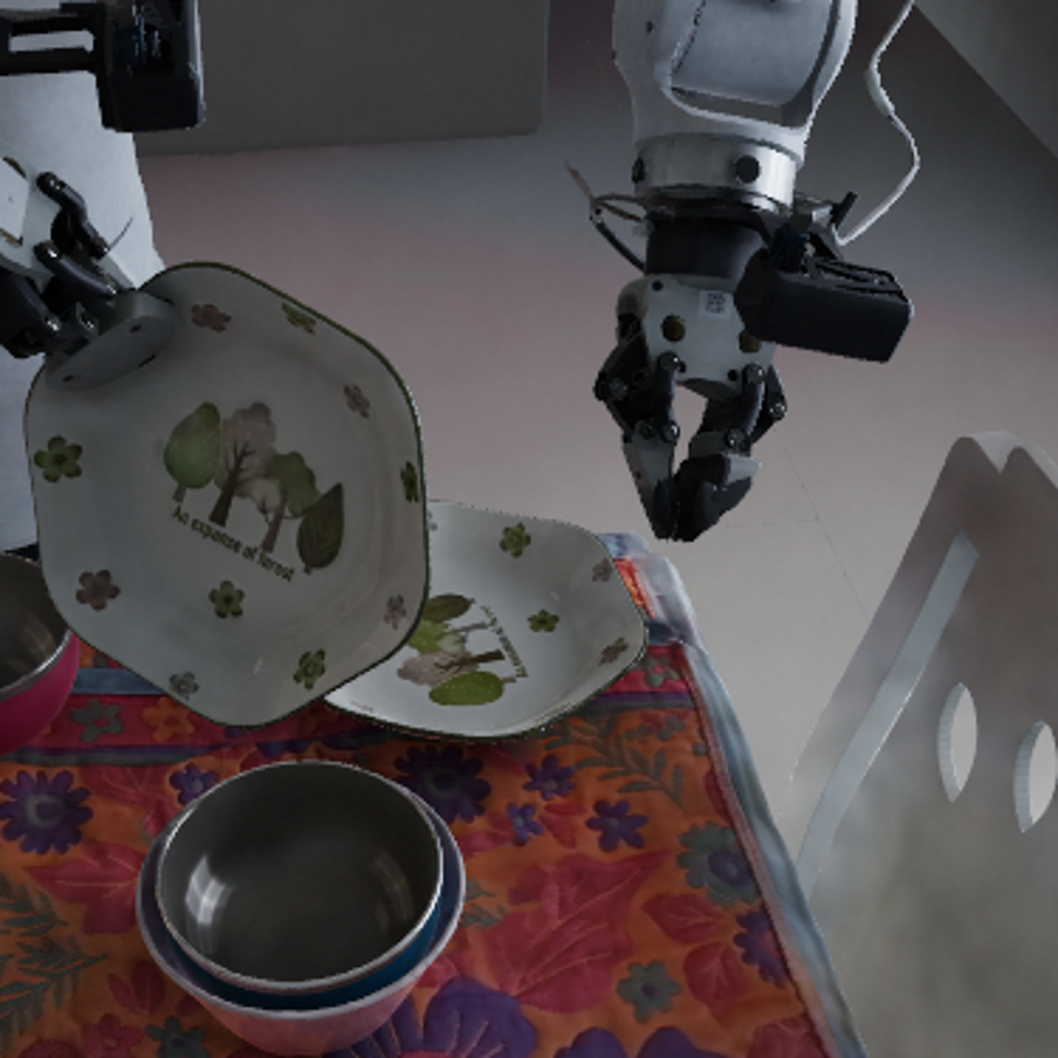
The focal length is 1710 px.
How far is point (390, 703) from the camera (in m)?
0.91
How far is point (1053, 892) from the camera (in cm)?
79.3
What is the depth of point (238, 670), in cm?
76.3
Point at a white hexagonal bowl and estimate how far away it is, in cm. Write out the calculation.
Position in the image: (241, 441)
Edge pixels: (202, 262), (258, 727)
Apparent size = sqrt((258 - 202)**2 + (727 - 262)**2) = 468 px
Real size ~ 20.1 cm
Distance = focal length * real size / apparent size = 1710 * 20.1 / 468 = 73.4 cm
